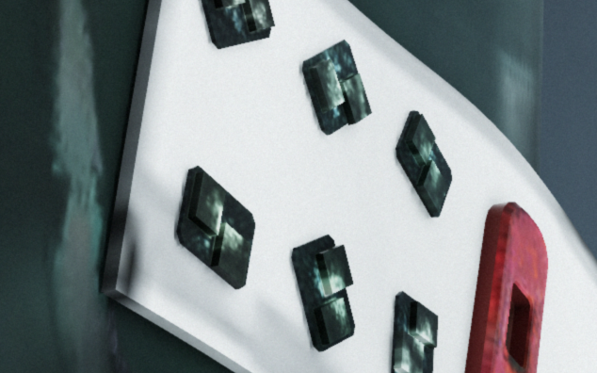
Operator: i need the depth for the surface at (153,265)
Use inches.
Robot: The picture puts the surface at (153,265) at a depth of 11.7 inches.
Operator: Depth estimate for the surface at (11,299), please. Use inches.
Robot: Seen from the camera, the surface at (11,299) lies at a depth of 10.7 inches.
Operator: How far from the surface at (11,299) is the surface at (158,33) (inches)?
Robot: The surface at (158,33) and the surface at (11,299) are 2.5 inches apart.
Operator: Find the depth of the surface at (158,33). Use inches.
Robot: The surface at (158,33) is at a depth of 12.2 inches.
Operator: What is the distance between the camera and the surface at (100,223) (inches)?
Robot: In this image, the depth of the surface at (100,223) is roughly 11.5 inches.
